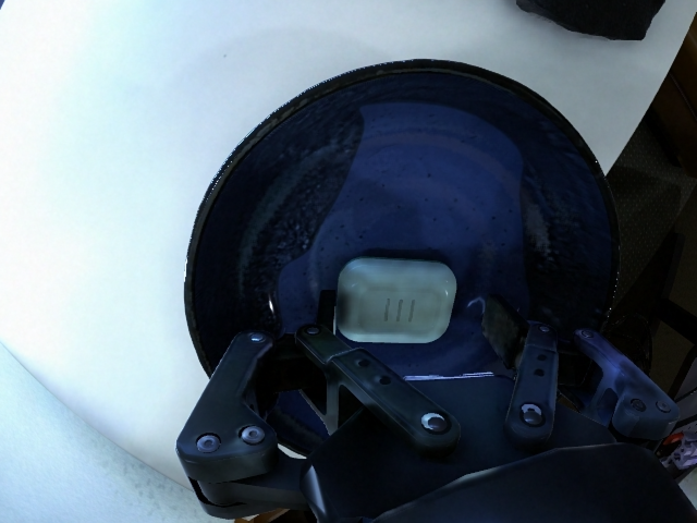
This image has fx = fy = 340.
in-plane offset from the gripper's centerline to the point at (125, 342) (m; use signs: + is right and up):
-0.190, -0.047
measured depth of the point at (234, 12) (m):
0.143
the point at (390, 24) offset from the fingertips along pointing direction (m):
0.022
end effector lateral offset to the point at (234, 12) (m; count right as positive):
-0.091
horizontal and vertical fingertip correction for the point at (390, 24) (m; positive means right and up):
-0.010, 0.141
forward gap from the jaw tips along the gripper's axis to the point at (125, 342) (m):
0.021
